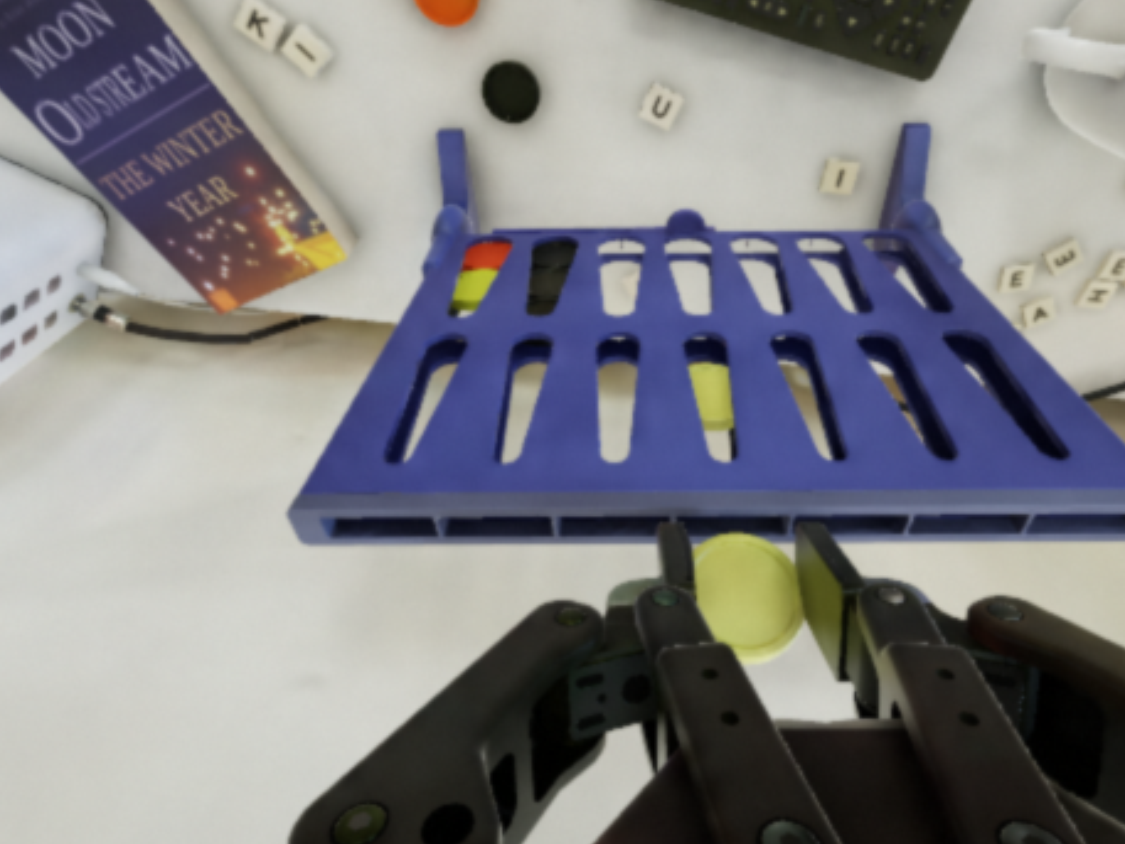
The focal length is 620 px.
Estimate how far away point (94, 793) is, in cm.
23.5
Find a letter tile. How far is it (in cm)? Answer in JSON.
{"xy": [259, 15], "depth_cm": 31.4}
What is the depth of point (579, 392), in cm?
22.1
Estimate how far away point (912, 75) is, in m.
0.309
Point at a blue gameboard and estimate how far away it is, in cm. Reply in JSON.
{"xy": [1069, 471], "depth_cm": 18.7}
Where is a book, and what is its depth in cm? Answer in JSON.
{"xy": [176, 131], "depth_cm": 32.6}
